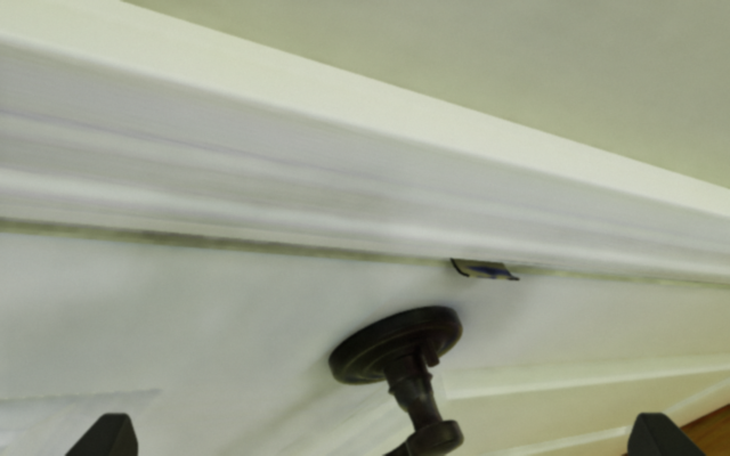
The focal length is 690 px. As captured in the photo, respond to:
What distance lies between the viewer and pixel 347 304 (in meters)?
0.276

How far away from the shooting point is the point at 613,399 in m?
0.669

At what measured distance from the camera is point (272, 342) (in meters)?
0.283

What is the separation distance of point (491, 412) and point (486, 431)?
0.068 metres

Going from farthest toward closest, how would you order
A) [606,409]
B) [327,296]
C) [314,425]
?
[606,409]
[314,425]
[327,296]

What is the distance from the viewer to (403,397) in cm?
31.0

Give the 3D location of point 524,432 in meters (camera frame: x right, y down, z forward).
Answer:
(0.151, 0.194, 0.660)

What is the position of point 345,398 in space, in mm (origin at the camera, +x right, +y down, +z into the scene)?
(-11, 93, 380)

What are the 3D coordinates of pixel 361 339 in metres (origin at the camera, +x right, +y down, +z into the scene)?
(-0.002, 0.048, 0.302)

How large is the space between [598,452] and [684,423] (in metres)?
0.168

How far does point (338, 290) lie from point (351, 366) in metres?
0.068

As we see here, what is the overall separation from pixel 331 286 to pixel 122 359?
0.080 meters

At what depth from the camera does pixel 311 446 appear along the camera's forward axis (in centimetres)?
44.3

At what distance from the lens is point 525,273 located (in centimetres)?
31.2

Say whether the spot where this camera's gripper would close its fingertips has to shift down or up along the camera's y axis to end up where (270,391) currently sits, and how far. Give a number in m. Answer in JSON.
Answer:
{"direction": "down", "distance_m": 0.043}

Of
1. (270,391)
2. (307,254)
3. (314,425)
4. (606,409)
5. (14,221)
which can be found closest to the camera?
(14,221)

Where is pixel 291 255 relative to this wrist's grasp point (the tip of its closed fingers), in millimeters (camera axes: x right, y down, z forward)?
(-27, -26, 108)

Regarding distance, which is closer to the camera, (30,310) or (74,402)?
(30,310)

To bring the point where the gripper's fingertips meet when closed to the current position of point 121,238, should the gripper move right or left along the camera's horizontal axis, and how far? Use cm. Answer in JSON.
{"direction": "left", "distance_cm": 7.0}

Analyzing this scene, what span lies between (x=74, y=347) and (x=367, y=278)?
105mm

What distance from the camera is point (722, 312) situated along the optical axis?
1.673ft

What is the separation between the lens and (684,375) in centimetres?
69.0

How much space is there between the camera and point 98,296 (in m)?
0.211

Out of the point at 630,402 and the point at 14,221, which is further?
the point at 630,402

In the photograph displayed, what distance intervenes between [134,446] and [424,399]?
0.203m

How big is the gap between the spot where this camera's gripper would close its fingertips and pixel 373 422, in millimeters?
369

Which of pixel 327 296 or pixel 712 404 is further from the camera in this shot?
pixel 712 404
